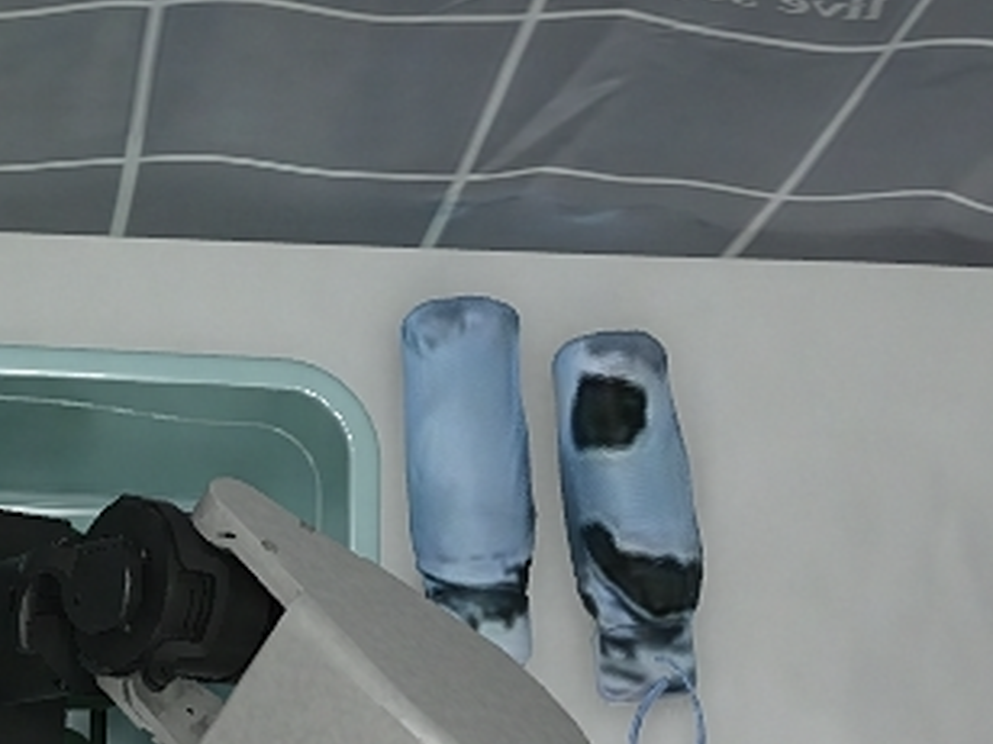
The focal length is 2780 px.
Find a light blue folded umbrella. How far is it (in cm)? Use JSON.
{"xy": [456, 468], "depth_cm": 125.3}
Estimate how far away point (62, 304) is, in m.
1.29
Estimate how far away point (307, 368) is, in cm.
111.8
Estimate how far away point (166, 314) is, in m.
1.30
